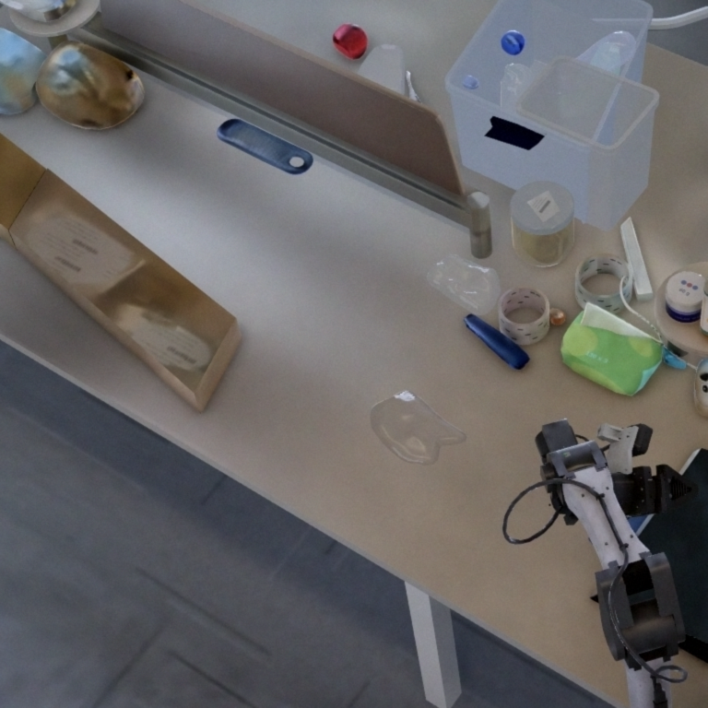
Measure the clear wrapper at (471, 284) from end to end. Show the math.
Physical span ≈ 12.3 cm
Edge pixels: (437, 263), (496, 299)
Span in pixels = √((496 - 437)² + (299 - 263)²) = 69 px
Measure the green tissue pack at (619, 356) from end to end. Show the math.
Physical span ≈ 15.9 cm
Edge pixels: (568, 328), (651, 374)
Span in pixels = √((651 - 568)² + (374 - 328)²) = 95 px
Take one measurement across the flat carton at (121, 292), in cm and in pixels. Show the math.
Physical span ≈ 15.7 cm
Edge pixels: (96, 321), (156, 254)
Span in pixels = √((156 - 96)² + (321 - 254)²) = 90 px
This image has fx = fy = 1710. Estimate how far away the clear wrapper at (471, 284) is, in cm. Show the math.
Distance from the camera = focal length × physical span / span in pixels = 1710 × 12.3 / 69 = 304.8 cm
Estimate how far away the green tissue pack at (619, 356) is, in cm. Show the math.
Distance from the camera = focal length × physical span / span in pixels = 1710 × 15.9 / 95 = 286.2 cm
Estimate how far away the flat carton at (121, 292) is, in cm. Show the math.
Distance from the camera = focal length × physical span / span in pixels = 1710 × 15.7 / 90 = 298.3 cm
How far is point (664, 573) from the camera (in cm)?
211.3
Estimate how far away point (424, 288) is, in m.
2.978
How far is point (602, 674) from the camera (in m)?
2.528
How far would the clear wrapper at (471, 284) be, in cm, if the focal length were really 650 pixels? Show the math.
Distance from the camera = focal length × physical span / span in pixels = 650 × 12.3 / 69 = 115.9 cm
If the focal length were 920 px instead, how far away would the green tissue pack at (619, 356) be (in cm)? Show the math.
Distance from the camera = focal length × physical span / span in pixels = 920 × 15.9 / 95 = 154.0 cm
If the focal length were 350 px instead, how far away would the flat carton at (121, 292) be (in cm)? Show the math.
Distance from the camera = focal length × physical span / span in pixels = 350 × 15.7 / 90 = 61.1 cm
